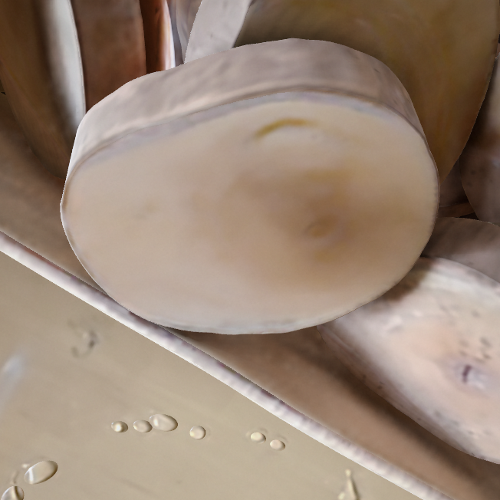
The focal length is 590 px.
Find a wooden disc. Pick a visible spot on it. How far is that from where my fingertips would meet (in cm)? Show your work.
Where the fingertips would meet: at (244, 240), depth ≈ 8.3 cm
Wooden disc: at (227, 187), depth ≈ 10.6 cm
Forward = object depth − fingertip depth = 10.6 − 8.3 = 2.3 cm
Right of the fingertips ≈ -0.3 cm
Down from the fingertips ≈ -1.2 cm
Total distance = √(forward² + right² + down²) = √(2.3² + (-0.3)² + (-1.2)²) = 2.6 cm
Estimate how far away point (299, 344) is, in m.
0.183
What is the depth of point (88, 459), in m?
0.226
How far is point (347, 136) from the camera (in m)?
0.100
